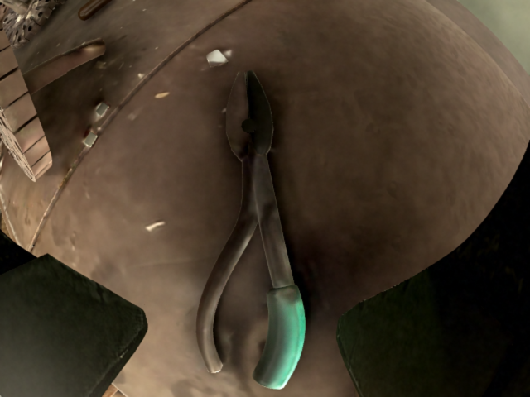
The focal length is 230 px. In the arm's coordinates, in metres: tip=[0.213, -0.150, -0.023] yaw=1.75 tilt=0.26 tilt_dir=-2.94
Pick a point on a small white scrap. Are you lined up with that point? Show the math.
Small white scrap: pixel (214, 58)
Spot straight below the gripper: (243, 289)
Error right in the image ≈ -0.022 m
Error up in the image ≈ 0.140 m
Image right, in the arm's axes = (cos(yaw), sin(yaw)) = (cos(1.75), sin(1.75)) = (-0.178, 0.984)
Image up, in the arm's axes = (-sin(yaw), cos(yaw)) = (-0.984, -0.178)
Move = error right × image right + error up × image up = -0.022 × (-0.178, 0.984) + 0.140 × (-0.984, -0.178) = (-0.134, -0.047) m
Target = tip + move = (0.213, -0.150) + (-0.134, -0.047) = (0.079, -0.197) m
Length of the move = √((-0.134)² + (-0.047)²) = 0.142 m
Lined up (within 0.02 m)? 0.142 ≥ 0.02, so no
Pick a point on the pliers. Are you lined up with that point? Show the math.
Pliers: pixel (261, 192)
Spot straight below the gripper: (243, 289)
Error right in the image ≈ 0.010 m
Error up in the image ≈ 0.049 m
Image right, in the arm's axes = (cos(yaw), sin(yaw)) = (cos(1.75), sin(1.75)) = (-0.178, 0.984)
Image up, in the arm's axes = (-sin(yaw), cos(yaw)) = (-0.984, -0.178)
Move = error right × image right + error up × image up = 0.010 × (-0.178, 0.984) + 0.049 × (-0.984, -0.178) = (-0.050, 0.001) m
Target = tip + move = (0.213, -0.150) + (-0.050, 0.001) = (0.163, -0.149) m
Length of the move = √((-0.050)² + 0.001²) = 0.050 m
Lined up (within 0.02 m)? 0.050 ≥ 0.02, so no
